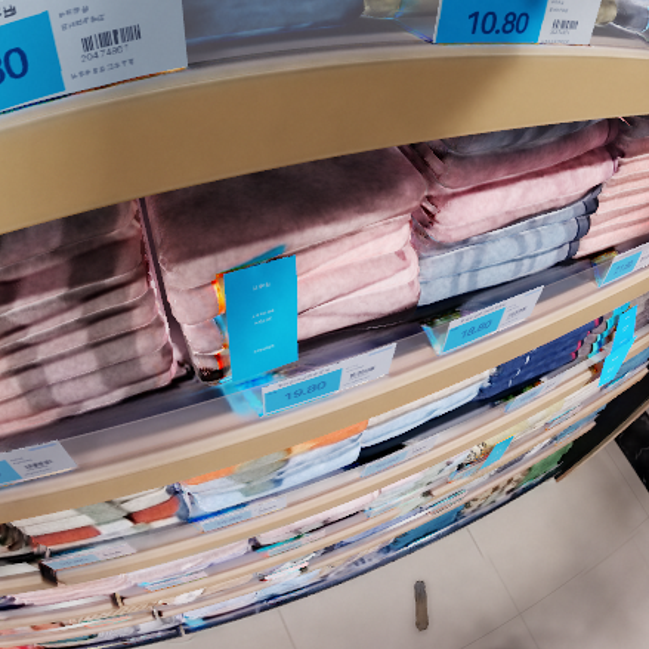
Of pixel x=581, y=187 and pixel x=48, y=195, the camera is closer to pixel x=48, y=195.
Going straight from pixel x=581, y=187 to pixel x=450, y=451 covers 367 millimetres.
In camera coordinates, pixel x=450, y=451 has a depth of 604 millimetres.
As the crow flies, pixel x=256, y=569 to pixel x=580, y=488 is 1229 millimetres.
